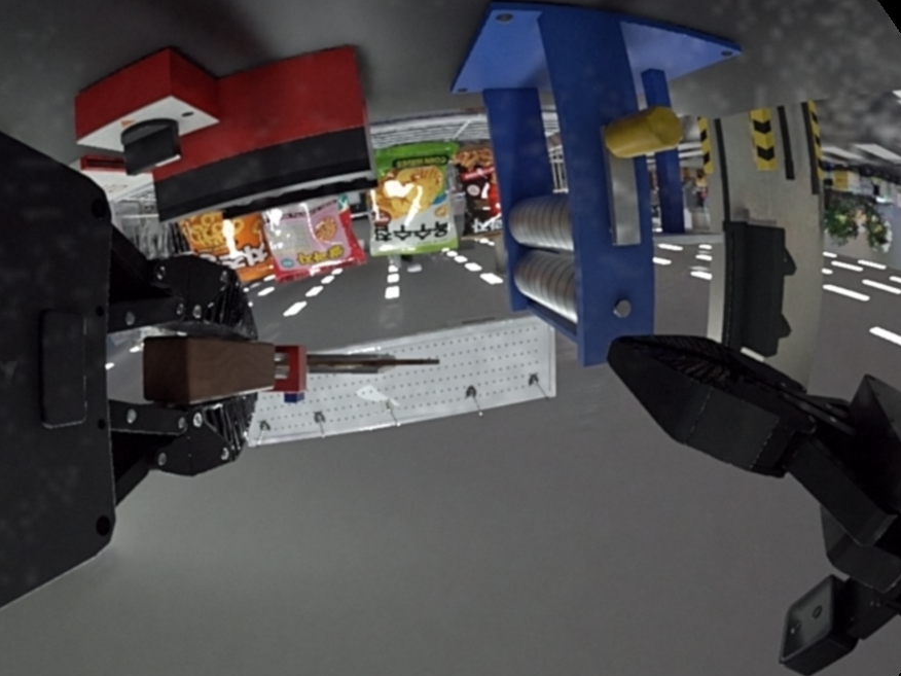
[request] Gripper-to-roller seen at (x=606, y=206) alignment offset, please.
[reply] Right by 19.2 cm, then up by 8.8 cm
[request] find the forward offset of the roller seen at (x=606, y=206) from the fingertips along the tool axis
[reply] 0.8 cm
